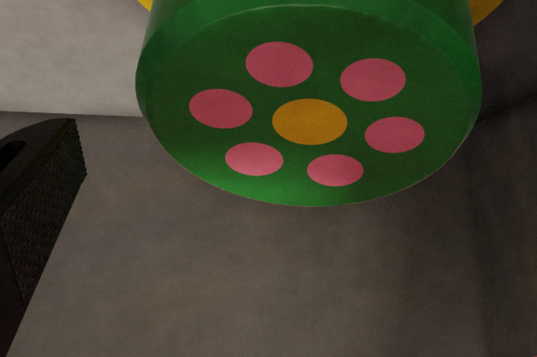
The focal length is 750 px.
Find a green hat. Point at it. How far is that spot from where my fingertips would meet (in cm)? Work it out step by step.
Where the fingertips would meet: at (327, 148), depth ≈ 11.0 cm
Green hat: at (249, 57), depth ≈ 10.0 cm
Forward = object depth - fingertip depth = 10.0 - 11.0 = -1.0 cm
Right of the fingertips ≈ -1.0 cm
Down from the fingertips ≈ -1.3 cm
Distance = √(forward² + right² + down²) = √((-1.0)² + (-1.0)² + (-1.3)²) = 1.9 cm
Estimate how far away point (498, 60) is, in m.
0.177
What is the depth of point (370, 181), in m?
0.123
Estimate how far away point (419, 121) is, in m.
0.111
